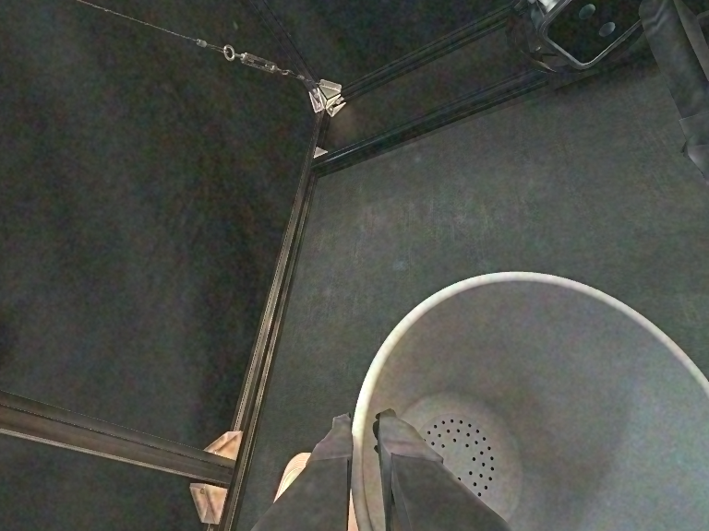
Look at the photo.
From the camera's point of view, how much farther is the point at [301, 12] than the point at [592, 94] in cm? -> About 20.1 centimeters
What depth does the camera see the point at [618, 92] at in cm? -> About 40.9 centimeters
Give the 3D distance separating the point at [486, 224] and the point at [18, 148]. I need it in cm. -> About 40.2 centimeters
